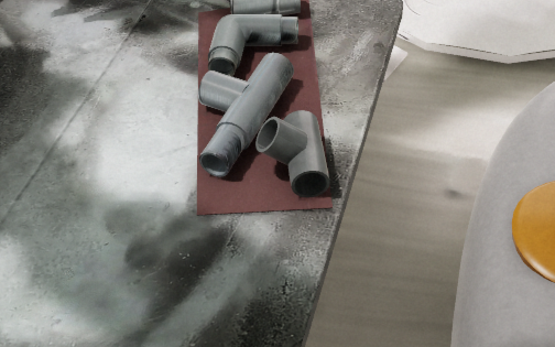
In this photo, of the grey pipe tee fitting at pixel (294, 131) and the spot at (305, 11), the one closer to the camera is the grey pipe tee fitting at pixel (294, 131).
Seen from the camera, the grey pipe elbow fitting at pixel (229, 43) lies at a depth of 0.64 meters.
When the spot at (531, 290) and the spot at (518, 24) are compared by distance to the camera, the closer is the spot at (531, 290).
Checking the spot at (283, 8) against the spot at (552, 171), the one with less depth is the spot at (552, 171).
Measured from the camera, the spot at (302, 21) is 0.71 meters away.
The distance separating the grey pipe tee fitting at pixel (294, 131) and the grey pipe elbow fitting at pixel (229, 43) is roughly 0.13 meters.
